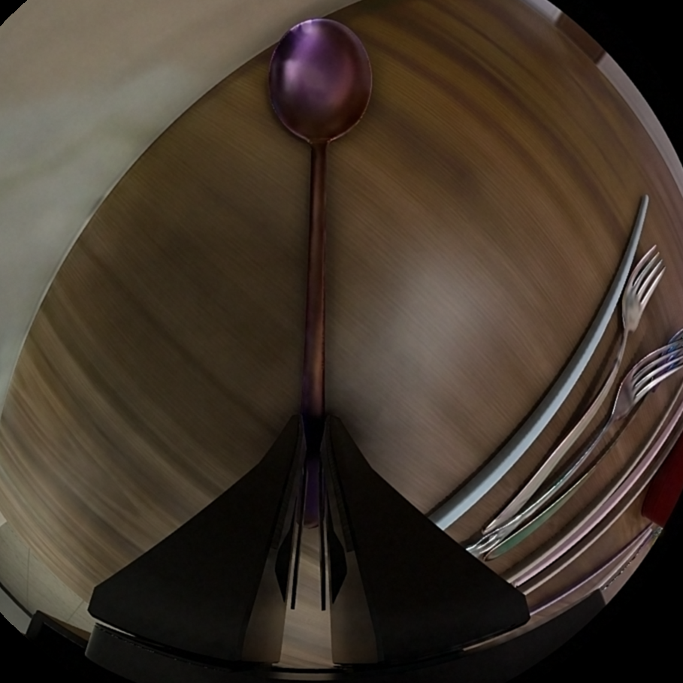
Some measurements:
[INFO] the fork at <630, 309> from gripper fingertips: 170 mm
